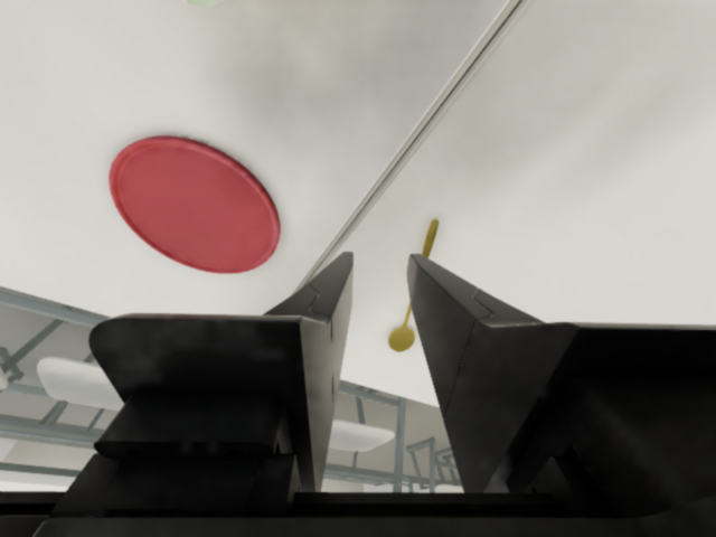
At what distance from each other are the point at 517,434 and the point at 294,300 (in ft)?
0.170

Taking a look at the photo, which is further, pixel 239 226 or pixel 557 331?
pixel 239 226

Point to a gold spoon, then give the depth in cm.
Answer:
[406,337], 24.7 cm

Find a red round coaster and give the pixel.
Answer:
(182, 194)

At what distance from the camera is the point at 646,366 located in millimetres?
40

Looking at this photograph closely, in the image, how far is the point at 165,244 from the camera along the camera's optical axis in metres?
0.175

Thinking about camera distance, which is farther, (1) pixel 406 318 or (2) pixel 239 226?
(1) pixel 406 318

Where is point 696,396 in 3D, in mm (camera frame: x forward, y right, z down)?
(38, 47, 18)

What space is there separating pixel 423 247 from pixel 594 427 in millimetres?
142

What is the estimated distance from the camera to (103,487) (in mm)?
37

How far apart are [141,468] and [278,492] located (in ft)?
0.064

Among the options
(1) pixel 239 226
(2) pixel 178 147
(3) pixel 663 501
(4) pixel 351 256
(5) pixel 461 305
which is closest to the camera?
(3) pixel 663 501

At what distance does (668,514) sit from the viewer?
0.093ft

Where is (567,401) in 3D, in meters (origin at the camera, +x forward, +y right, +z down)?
(0.042, 0.032, 0.020)

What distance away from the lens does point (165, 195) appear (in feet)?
0.493

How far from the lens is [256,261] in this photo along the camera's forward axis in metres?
0.184

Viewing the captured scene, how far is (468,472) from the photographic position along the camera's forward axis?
2.63 inches

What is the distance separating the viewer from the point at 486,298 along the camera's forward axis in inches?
2.80

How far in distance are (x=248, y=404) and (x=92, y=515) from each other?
21 millimetres
